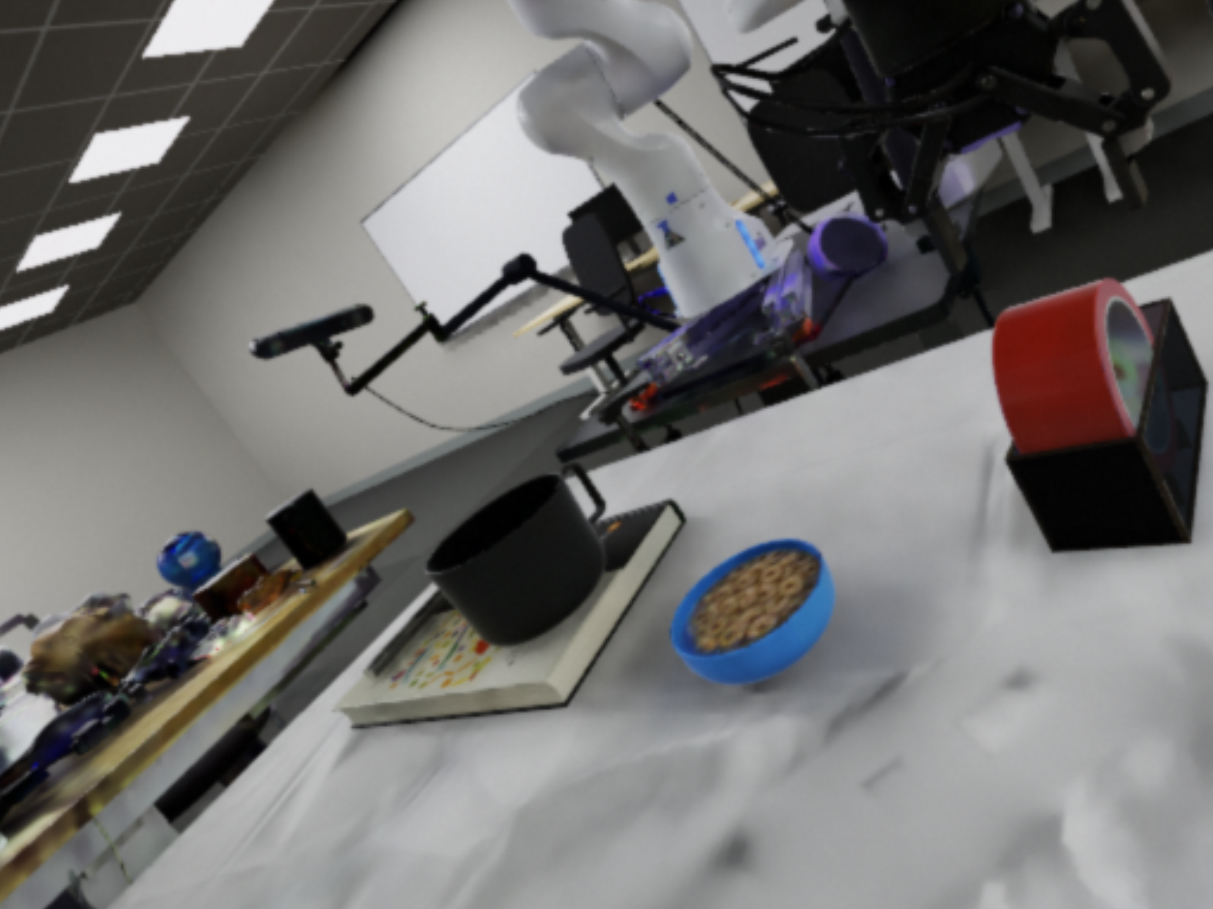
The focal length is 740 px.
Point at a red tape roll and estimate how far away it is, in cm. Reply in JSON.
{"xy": [1062, 357], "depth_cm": 34.2}
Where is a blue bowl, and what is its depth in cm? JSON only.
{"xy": [734, 606], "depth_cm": 43.1}
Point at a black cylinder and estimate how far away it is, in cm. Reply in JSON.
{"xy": [295, 528], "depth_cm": 107.8}
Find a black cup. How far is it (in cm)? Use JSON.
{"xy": [549, 539], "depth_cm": 53.8}
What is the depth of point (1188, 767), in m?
0.250
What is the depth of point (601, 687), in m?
0.499
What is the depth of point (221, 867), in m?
0.567
